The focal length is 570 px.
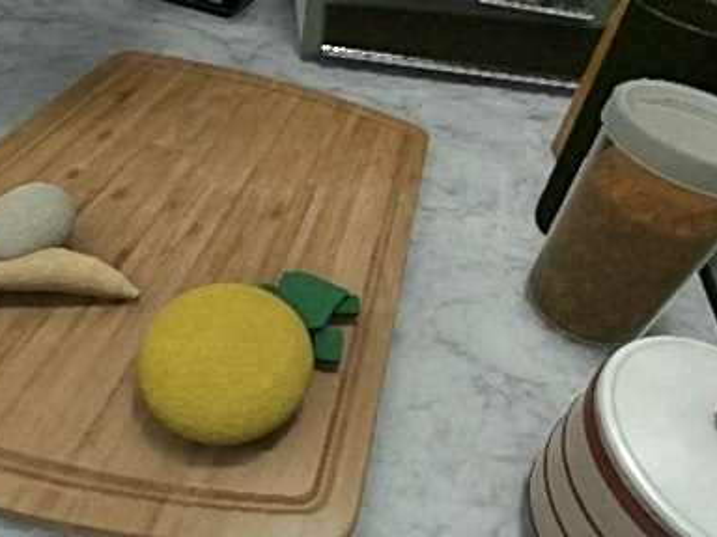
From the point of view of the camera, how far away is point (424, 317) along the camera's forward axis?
0.371 meters

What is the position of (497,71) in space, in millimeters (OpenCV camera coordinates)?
(157, -222, 641)

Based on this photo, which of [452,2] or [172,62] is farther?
[452,2]

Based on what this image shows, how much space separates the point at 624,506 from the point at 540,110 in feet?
1.695

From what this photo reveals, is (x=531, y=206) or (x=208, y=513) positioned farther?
(x=531, y=206)

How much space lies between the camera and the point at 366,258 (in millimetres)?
384

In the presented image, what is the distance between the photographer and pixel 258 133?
0.472 metres

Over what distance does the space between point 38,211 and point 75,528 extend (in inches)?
6.36

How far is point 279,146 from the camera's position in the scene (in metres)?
0.463

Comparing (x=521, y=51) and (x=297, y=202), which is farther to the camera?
(x=521, y=51)

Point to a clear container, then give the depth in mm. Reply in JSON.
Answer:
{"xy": [637, 232], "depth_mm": 313}

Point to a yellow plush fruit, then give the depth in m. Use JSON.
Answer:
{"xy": [243, 349], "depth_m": 0.259}

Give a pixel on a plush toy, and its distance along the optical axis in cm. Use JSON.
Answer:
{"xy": [32, 224], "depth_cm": 29.7}

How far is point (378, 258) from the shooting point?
389 mm

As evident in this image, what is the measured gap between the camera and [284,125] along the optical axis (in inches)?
19.22

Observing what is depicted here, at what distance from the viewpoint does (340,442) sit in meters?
0.281

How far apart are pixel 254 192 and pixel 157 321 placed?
165 mm

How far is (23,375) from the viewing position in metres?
0.276

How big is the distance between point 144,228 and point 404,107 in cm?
31.7

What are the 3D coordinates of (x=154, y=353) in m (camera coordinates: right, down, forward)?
(-0.092, 0.038, 0.257)
